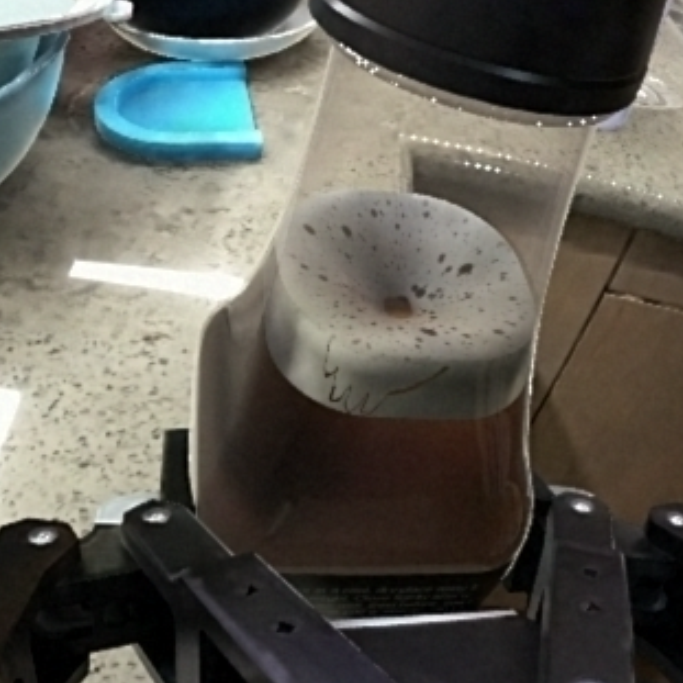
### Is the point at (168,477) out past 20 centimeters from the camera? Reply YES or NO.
NO

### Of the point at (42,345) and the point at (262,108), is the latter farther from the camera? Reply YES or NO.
YES

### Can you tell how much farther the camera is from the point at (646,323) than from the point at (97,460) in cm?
approx. 32.5 centimeters

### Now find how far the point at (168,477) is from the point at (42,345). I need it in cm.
approx. 22.1 centimeters

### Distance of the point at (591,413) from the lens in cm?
approx. 71.0 centimeters

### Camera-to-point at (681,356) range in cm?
approx. 63.8 centimeters

